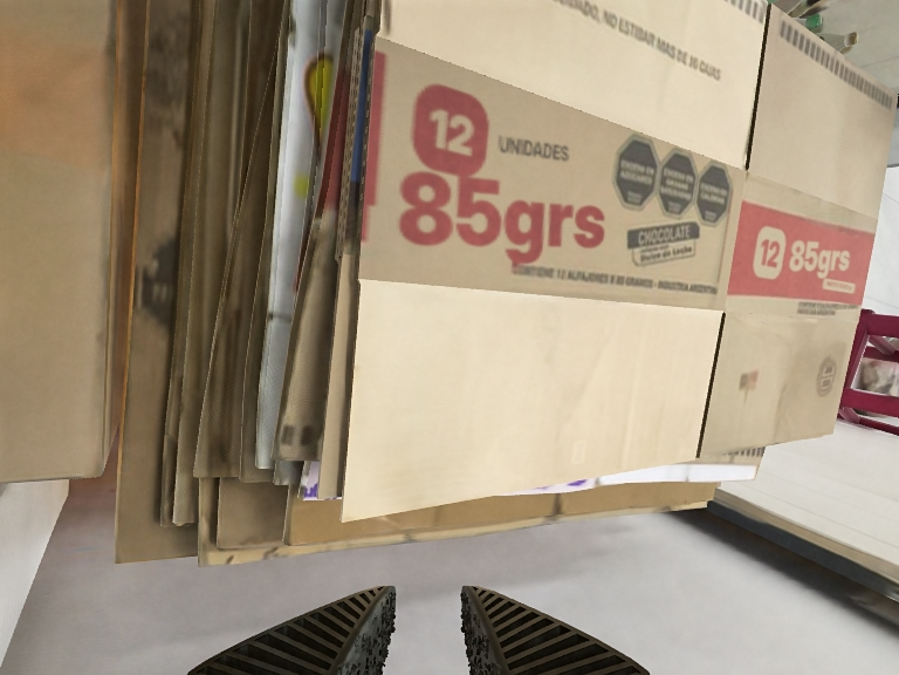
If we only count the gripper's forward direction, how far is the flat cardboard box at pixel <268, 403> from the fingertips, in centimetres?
11.5 cm.

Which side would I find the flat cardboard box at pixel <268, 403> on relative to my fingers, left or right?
Left.

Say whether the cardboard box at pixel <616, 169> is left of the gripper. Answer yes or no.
No.

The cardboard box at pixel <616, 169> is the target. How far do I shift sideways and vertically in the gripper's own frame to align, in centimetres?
Right: 8.7 cm, up: 15.3 cm.

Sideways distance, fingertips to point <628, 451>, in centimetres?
Right: 10.8 cm.

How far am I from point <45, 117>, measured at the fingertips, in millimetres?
298 mm.

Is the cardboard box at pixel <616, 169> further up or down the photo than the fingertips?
Up.

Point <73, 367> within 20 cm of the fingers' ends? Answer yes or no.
No.

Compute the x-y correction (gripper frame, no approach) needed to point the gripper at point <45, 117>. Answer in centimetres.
Left: 20.2 cm, up: 18.3 cm.

